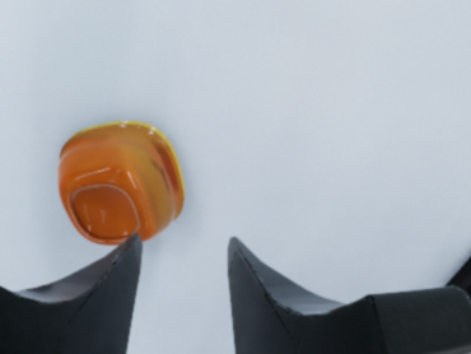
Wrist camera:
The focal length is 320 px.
### By how much should the gripper move forward to bring its tips level with the small orange dish at pixel column 127, row 164?
A. 1.5 cm
B. 3.1 cm
C. 0.7 cm
D. 6.3 cm
D. 6.3 cm

### how far is the small orange dish at pixel column 127, row 164 off the gripper centerline, left or right?
A. left: 3.9 cm
B. right: 3.9 cm
A. left: 3.9 cm

### What distance along the pointing axis separates the jaws from the spot at pixel column 75, row 148?
A. 8.1 cm
B. 5.4 cm
A. 8.1 cm

### gap between jaw tips and the spot at pixel column 194, row 138?
A. 10.2 cm
B. 17.8 cm
A. 10.2 cm

